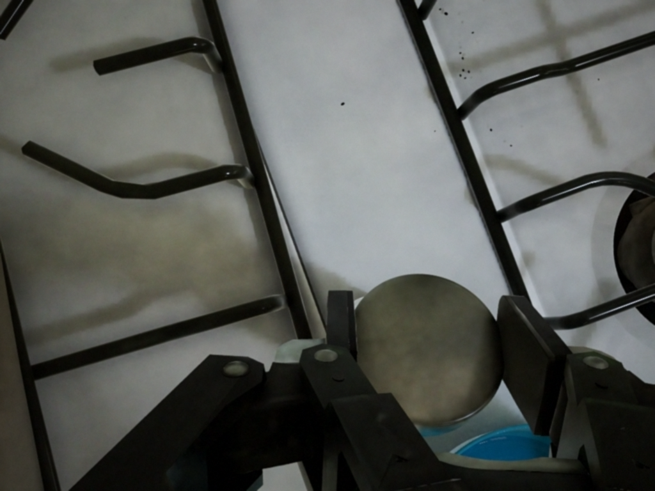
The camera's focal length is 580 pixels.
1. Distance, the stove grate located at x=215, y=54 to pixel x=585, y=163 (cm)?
21.1 centimeters
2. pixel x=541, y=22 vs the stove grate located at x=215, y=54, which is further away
pixel x=541, y=22
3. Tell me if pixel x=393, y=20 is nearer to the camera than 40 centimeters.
yes
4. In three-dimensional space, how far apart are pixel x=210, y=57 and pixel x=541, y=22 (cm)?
19.7 centimeters
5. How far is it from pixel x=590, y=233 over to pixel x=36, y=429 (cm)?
28.9 centimeters
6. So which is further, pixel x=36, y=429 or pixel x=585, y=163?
pixel x=585, y=163
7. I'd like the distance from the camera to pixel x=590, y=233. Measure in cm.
32.2 centimeters
